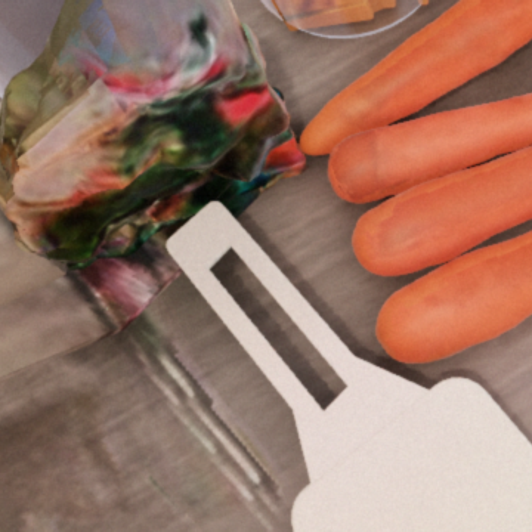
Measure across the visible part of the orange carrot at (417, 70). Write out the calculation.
Real size ≈ 3.4 cm
Endpoints: (399, 45), (437, 97)
Apparent size = √((437 − 399)² + (97 − 45)²) = 64 px
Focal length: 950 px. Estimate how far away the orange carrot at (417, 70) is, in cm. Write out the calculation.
Depth = focal length × real size ÷ apparent size = 950 × 3.4 ÷ 64 = 50.5 cm
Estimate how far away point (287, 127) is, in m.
0.474
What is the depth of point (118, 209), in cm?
47.8
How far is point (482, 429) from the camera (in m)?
0.420
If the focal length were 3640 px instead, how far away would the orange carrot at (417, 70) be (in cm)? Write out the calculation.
Depth = focal length × real size ÷ apparent size = 3640 × 3.4 ÷ 64 = 193.4 cm
